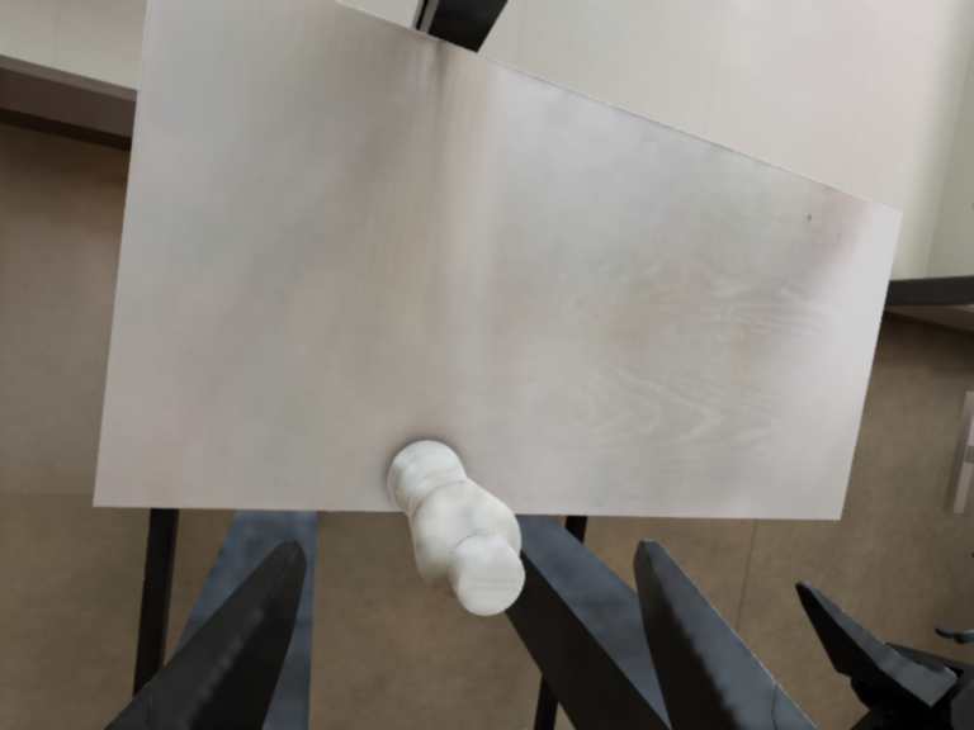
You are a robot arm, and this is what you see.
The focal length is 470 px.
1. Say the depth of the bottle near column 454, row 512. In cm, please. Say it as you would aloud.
twenty-seven centimetres
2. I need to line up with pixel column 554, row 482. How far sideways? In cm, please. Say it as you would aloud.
right seven centimetres
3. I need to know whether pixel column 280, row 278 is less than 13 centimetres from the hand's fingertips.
no
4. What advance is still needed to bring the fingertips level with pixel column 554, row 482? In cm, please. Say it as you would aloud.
twenty-five centimetres
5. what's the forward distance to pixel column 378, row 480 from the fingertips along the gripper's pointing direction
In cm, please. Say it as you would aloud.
twenty-one centimetres
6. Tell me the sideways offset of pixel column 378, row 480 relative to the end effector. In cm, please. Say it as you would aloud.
left nine centimetres
